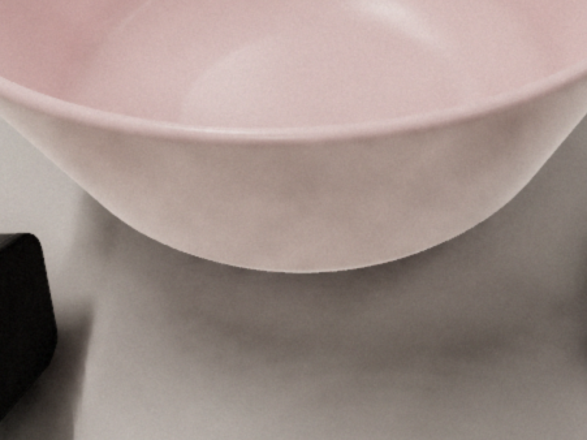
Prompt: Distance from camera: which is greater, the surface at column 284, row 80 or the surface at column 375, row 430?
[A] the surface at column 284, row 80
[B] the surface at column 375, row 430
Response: [A] the surface at column 284, row 80

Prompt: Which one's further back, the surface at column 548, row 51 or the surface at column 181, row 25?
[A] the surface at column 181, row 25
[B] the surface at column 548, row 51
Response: [A] the surface at column 181, row 25

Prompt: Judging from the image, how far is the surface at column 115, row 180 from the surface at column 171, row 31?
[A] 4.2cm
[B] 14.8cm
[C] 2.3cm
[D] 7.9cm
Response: [D] 7.9cm

